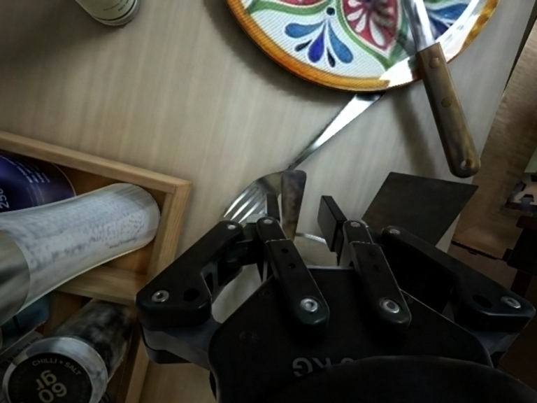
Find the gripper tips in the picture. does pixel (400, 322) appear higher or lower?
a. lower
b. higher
a.

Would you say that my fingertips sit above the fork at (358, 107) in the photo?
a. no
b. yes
a.

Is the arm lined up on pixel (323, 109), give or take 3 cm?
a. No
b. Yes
a.

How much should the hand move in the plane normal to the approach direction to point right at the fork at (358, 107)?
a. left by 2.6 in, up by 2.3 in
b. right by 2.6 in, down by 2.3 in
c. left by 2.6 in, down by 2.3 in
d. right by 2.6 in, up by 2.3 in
d.

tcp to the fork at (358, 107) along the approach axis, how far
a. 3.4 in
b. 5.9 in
a.

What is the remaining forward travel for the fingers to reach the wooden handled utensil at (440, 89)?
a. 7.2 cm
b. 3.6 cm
a.

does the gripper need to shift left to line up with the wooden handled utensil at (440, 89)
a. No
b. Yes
a.

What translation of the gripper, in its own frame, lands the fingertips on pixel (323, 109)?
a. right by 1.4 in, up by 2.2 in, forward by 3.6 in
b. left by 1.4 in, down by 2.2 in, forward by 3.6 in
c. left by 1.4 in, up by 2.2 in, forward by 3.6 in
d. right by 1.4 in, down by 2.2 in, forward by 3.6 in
a.

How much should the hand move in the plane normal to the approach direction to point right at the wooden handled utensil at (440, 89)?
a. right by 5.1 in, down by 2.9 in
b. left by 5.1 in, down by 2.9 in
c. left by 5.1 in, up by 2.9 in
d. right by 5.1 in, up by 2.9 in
d.

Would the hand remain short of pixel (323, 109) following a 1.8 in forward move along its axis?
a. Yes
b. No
a.

